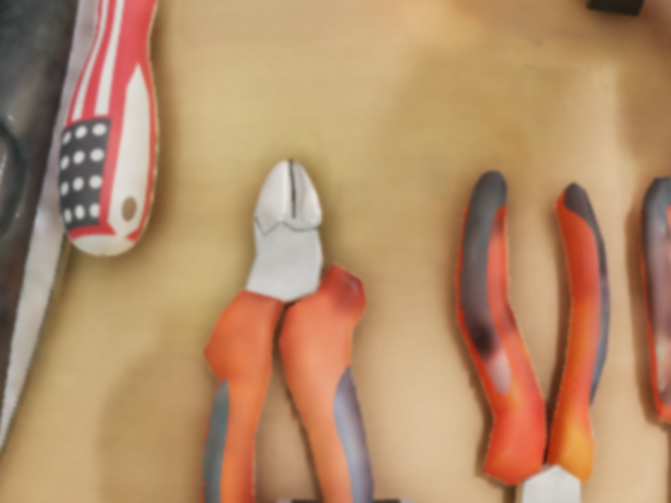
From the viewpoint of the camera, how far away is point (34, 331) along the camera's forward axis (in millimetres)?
187

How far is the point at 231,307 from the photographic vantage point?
0.185m

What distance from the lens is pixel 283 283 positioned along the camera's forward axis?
0.187m

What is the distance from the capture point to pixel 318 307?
184 mm

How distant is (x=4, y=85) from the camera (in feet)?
0.549

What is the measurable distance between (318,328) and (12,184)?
4.76 inches

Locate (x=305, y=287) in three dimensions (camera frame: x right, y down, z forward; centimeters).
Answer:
(-1.0, 1.2, 18.7)

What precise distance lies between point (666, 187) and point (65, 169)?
22.2cm

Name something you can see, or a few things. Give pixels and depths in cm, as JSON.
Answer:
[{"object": "orange combination pliers", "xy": [546, 485], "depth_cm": 17.6}]

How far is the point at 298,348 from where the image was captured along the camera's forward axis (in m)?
0.183

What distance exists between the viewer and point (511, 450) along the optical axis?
0.177 meters

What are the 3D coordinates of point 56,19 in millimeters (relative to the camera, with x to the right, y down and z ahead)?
(-106, -89, 181)

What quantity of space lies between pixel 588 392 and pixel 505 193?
77 mm

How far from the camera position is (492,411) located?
0.187 metres
